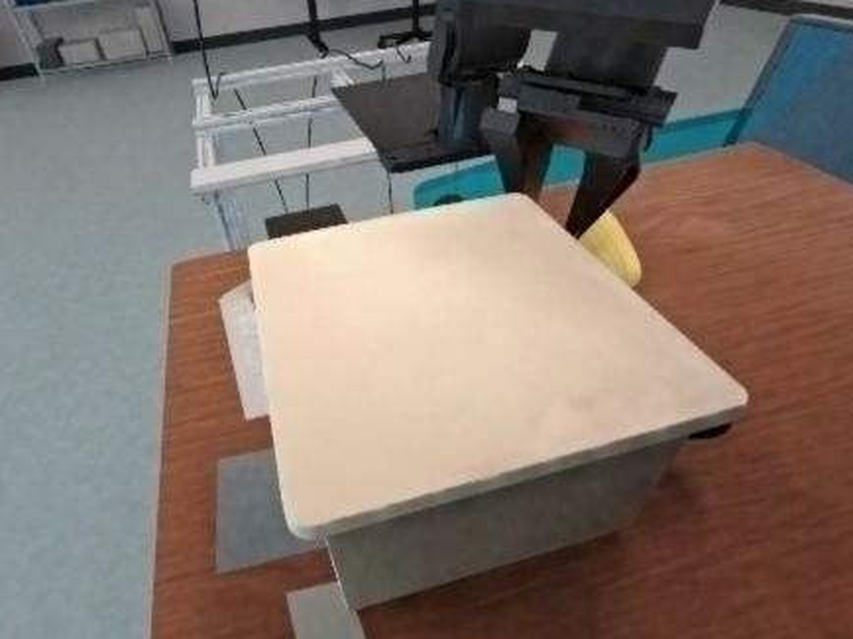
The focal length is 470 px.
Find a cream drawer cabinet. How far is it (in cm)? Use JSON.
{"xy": [449, 360], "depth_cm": 16.9}
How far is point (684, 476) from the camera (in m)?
0.24
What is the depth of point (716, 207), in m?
0.41
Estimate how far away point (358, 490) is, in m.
0.14
